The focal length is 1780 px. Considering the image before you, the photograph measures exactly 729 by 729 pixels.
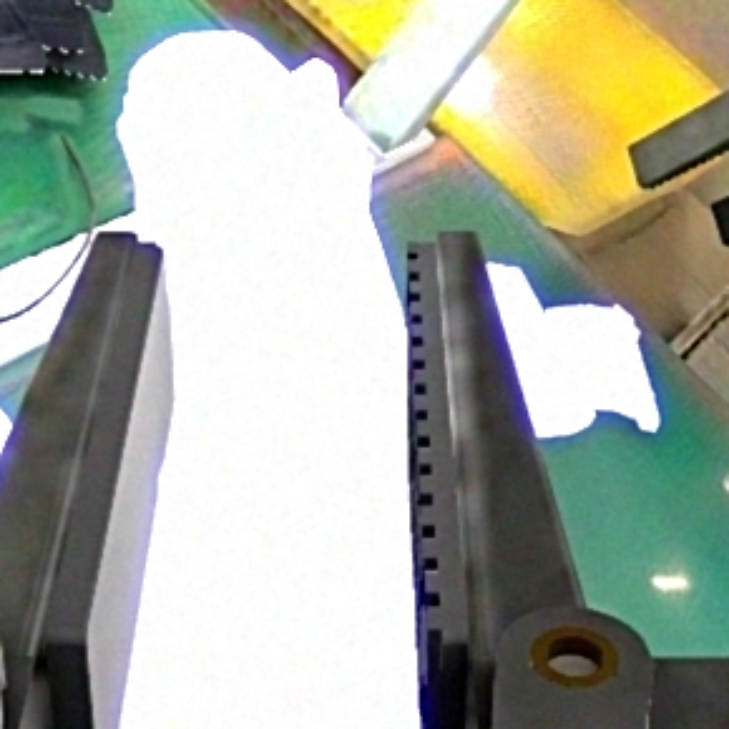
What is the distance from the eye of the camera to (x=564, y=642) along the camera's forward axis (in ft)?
0.407

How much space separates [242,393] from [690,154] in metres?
0.601

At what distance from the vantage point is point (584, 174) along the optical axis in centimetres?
125.6

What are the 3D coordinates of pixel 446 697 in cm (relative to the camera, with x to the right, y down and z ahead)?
(0.6, 2.5, 13.5)

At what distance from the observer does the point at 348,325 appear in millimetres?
172

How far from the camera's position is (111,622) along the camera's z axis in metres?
0.146

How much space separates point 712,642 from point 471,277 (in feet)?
2.246

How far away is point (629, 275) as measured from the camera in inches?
54.69

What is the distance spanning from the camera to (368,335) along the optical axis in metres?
0.173

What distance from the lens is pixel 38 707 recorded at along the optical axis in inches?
5.13

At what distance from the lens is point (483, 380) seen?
160 millimetres

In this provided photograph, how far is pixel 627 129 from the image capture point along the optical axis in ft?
4.289

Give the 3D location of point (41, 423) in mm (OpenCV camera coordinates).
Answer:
(-28, 5, 154)

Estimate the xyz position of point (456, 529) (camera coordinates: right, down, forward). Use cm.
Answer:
(0.7, 1.3, 14.3)
